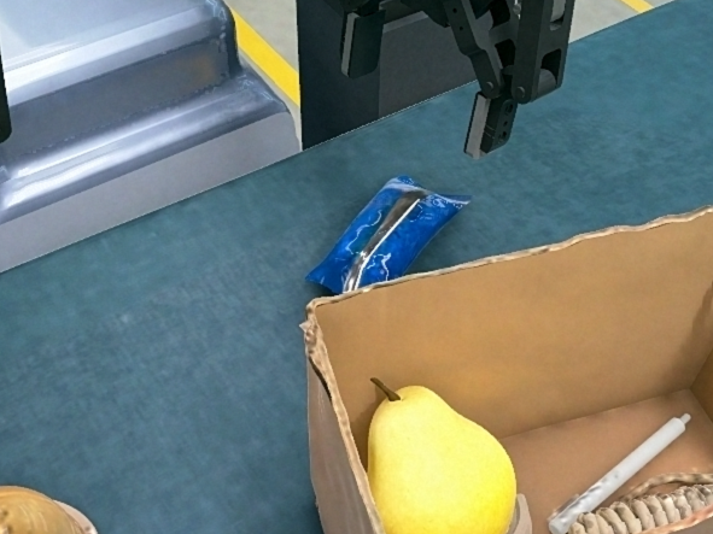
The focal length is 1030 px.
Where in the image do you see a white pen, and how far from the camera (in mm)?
(557, 518), 517 mm

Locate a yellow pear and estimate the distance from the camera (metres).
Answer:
(434, 456), 0.464 metres

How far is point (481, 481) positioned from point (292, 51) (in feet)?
5.508

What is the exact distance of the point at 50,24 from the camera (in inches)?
30.44

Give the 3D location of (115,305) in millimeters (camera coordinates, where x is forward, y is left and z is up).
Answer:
(628, 147, -23)

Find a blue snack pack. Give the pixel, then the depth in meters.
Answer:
(393, 213), 0.626 meters

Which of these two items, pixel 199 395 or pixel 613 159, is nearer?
pixel 199 395

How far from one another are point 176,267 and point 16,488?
0.197m

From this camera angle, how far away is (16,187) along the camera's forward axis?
0.763m

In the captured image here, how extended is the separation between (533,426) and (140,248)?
0.900ft

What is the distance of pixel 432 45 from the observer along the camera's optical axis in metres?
0.867

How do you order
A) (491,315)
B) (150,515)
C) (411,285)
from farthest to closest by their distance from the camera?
(150,515), (491,315), (411,285)

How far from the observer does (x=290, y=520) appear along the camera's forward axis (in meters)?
0.532

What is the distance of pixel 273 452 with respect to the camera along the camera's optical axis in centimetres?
55.9

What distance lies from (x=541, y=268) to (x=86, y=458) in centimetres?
26.9

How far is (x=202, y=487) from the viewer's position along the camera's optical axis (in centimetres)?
54.4

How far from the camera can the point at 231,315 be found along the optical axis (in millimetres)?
624

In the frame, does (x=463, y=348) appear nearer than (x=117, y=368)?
Yes

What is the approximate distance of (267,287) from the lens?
63.9cm

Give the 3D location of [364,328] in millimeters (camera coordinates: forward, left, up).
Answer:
(446, -4, -27)
